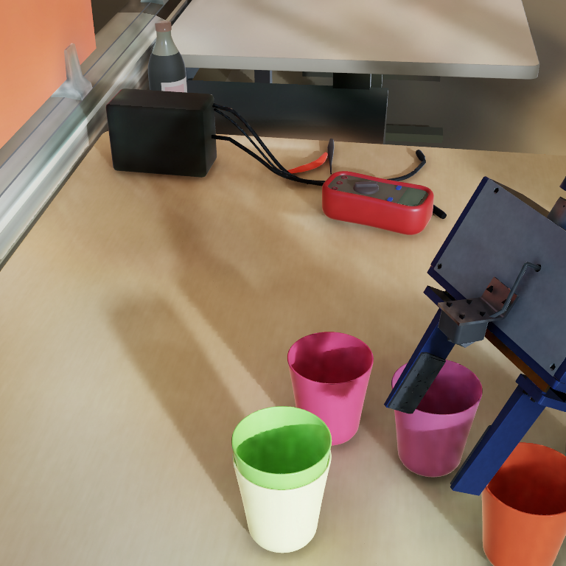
Question: Please report the distance between the lens and the pink plastic cup near (343, 357). (in inches)
Answer: 33.1 inches.

Question: the depth at the black box near (135, 122)? (in inches)
Answer: 50.0 inches.

Question: How far off is the spot at (432, 550) from whoever took this picture? (in inches)
Answer: 28.7 inches.

Question: How far does the black box near (135, 122) sit from the pink plastic cup near (343, 357)? (in inches)
Answer: 23.1 inches.

Question: Order the spot at (318, 250) and the pale yellow plastic cup near (279, 520) by distance to the camera: which is closest?
Answer: The pale yellow plastic cup near (279, 520).

Question: Depth-wise, how much farther is the spot at (435, 239) than the spot at (152, 388)? (in inches)
Answer: 9.7 inches.

